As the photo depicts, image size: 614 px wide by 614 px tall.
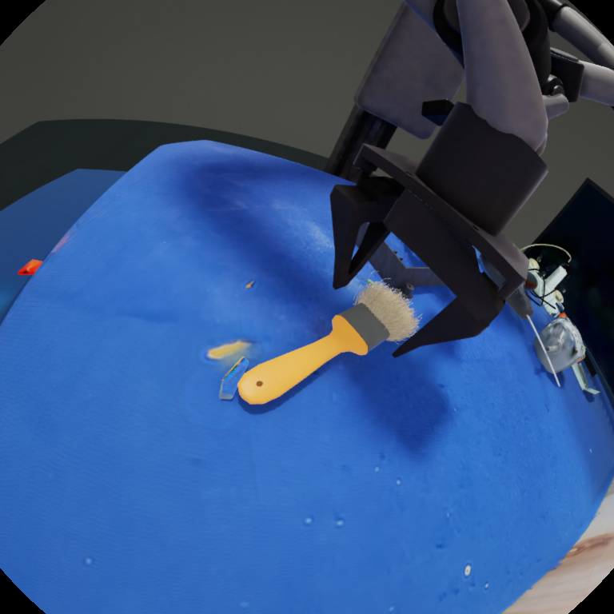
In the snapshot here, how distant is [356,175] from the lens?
2.098 feet

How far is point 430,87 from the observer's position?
366mm

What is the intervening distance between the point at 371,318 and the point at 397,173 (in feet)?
0.372

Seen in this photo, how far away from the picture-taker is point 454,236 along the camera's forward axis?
0.344 ft

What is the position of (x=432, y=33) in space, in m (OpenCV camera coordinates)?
(0.224, -0.486, 0.284)

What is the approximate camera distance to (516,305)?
13.61 inches

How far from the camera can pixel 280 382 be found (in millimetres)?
145

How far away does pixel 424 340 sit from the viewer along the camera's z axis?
14.2 cm

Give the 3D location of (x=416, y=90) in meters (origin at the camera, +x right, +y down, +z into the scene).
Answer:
(0.203, -0.400, 0.376)

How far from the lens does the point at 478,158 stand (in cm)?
8.8

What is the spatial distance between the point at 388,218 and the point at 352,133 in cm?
56.7

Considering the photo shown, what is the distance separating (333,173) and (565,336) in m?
0.597

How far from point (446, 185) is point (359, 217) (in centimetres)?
5.4

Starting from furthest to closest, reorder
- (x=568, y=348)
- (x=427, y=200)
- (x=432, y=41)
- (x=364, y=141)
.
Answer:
(x=364, y=141) → (x=432, y=41) → (x=568, y=348) → (x=427, y=200)

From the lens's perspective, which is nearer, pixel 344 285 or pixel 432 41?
pixel 344 285

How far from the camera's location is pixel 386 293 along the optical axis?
0.217 m

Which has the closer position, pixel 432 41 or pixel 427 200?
pixel 427 200
